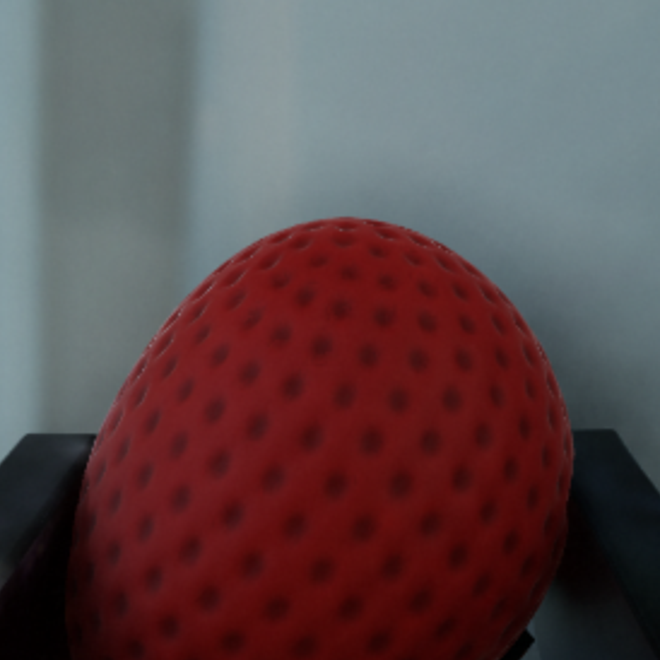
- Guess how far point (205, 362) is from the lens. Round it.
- Depth: 7 centimeters.
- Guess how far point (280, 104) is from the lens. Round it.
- Depth: 10 centimeters.
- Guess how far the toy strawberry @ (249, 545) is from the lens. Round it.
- Depth: 6 centimeters.
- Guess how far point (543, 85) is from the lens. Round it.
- Depth: 9 centimeters.
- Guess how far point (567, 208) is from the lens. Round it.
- Depth: 9 centimeters.
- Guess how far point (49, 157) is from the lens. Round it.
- Depth: 11 centimeters.
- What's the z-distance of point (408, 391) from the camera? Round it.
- Depth: 6 centimeters.
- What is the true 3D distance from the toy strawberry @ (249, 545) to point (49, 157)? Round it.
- They're about 7 centimeters apart.
